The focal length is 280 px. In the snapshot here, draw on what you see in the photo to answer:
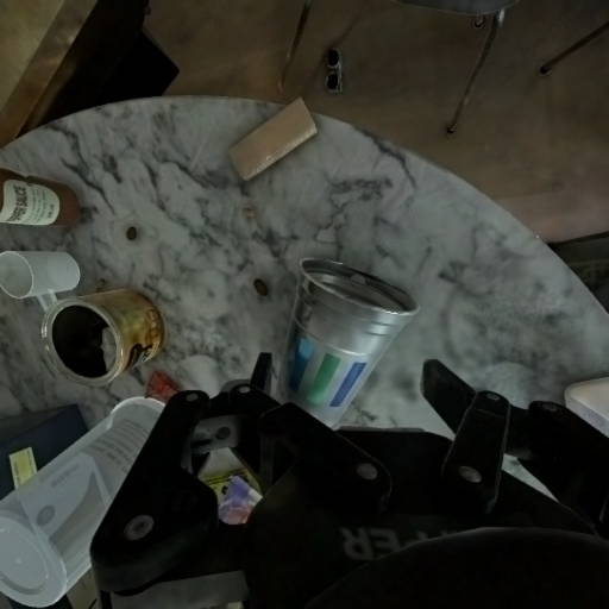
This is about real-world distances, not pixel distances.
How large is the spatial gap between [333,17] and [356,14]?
0.224 ft

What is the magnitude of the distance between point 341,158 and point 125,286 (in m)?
0.26

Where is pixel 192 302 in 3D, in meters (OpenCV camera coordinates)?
(-0.119, -0.002, 0.293)

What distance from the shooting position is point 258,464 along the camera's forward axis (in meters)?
0.10

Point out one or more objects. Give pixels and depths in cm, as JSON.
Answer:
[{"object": "sauce bottle", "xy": [26, 195], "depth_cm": 24.4}, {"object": "sunglasses", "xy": [334, 77], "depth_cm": 86.3}, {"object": "silver metal container", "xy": [328, 359], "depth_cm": 19.1}, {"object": "open cylindrical container", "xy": [130, 333], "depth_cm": 25.6}, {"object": "wooden block", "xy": [297, 127], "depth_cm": 22.6}, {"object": "chair", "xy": [498, 17], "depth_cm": 46.9}]

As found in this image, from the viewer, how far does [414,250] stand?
0.795ft

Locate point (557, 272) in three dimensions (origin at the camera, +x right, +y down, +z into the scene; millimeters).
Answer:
(206, -26, 226)

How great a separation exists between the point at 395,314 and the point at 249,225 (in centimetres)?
16.6

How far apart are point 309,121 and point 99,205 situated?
234 mm

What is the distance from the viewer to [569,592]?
0.03 m

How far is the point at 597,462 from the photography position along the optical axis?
0.08 meters

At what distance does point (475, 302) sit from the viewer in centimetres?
24.1

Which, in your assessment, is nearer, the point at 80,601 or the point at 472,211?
the point at 472,211

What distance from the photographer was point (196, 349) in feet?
0.99

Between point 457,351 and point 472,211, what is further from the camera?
point 457,351

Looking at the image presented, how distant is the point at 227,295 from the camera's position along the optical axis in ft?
0.93

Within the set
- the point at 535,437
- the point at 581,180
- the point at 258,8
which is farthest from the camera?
the point at 258,8

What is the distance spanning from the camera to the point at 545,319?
234 mm
